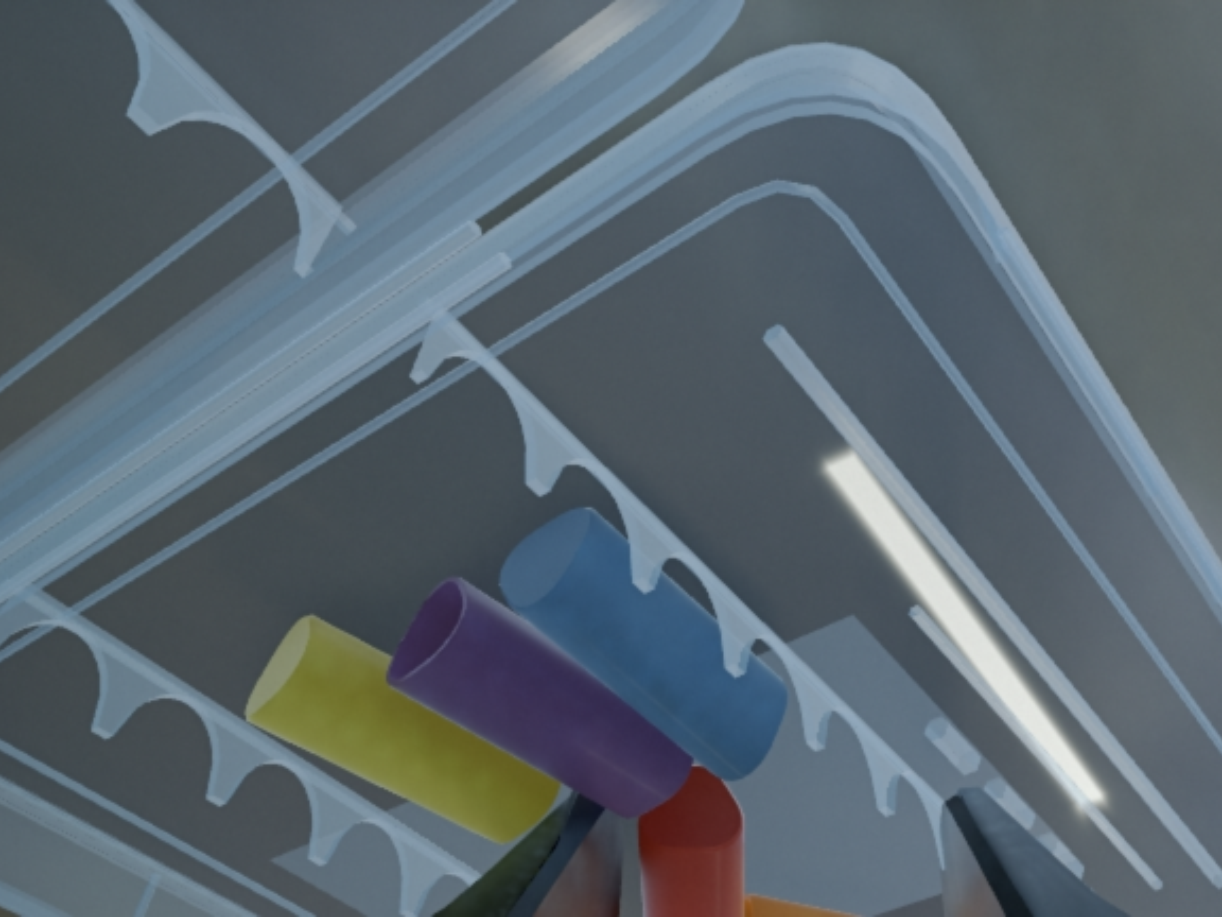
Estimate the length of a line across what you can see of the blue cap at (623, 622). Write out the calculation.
True size ≈ 3.4 cm
Edges: (528, 536), (767, 752)
Size in pixels = √((767 - 528)² + (752 - 536)²) = 322 px
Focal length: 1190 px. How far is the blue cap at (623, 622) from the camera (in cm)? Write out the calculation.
Depth = focal length · true size / size in pixels = 1190 · 3.4 / 322 = 12.6 cm
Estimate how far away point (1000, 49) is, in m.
0.09
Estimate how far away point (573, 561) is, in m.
0.11
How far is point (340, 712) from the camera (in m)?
0.12
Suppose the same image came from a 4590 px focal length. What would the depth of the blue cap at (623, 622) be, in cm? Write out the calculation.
Depth = focal length · true size / size in pixels = 4590 · 3.4 / 322 = 48.5 cm
